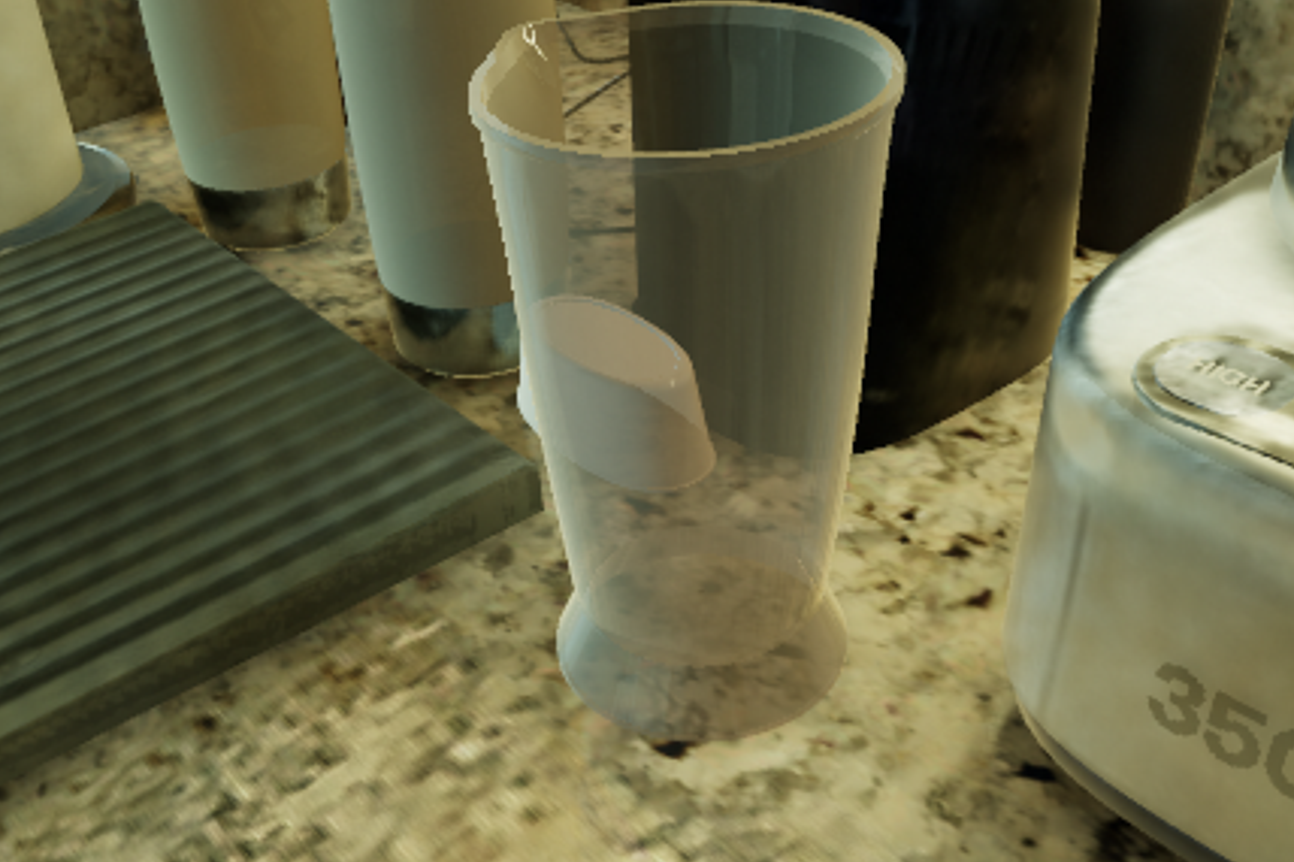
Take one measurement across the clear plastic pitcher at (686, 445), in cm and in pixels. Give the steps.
Physical size ≈ 20.3 cm
Opposite edges: (686, 3), (686, 740)
Size in pixels = 740 - 3 = 737 px
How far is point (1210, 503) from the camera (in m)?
0.30
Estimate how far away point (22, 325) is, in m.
0.63
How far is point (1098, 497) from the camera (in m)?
0.33
